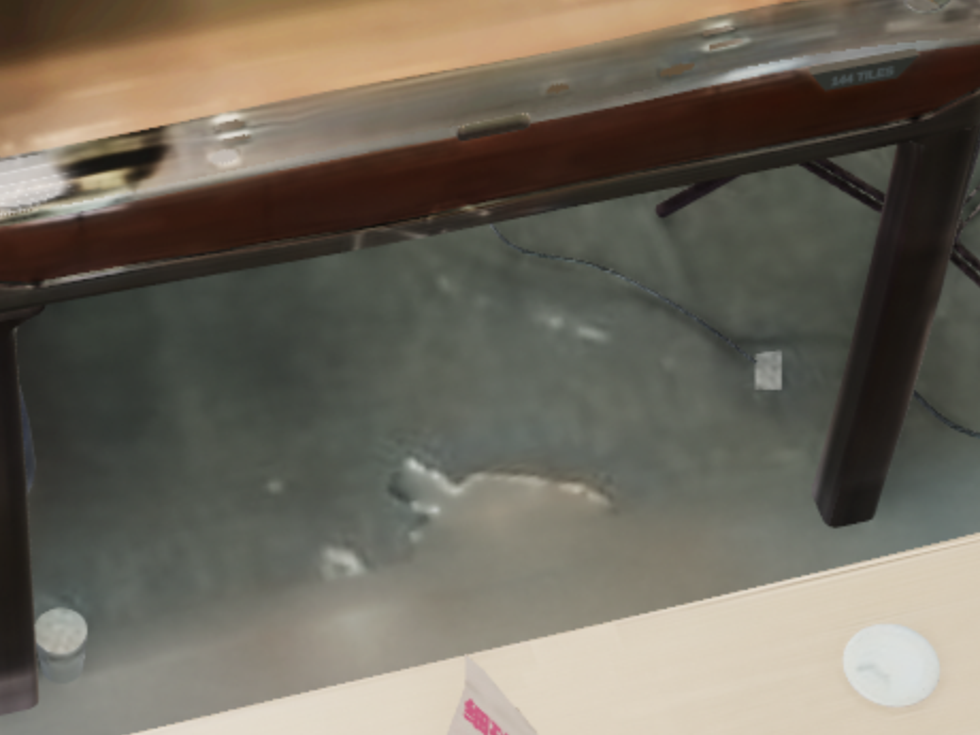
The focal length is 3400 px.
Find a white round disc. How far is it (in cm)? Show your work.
Position in the image: (878, 670)
Endpoints: (843, 665), (939, 665)
Apparent span = 939 − 843 = 96 px
Actual span ≈ 7.6 cm
Distance = focal length × actual span / apparent span = 3400 × 7.6 / 96 = 269.2 cm
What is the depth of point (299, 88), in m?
2.937
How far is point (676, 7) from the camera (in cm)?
302.5
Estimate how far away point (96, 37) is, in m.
2.957
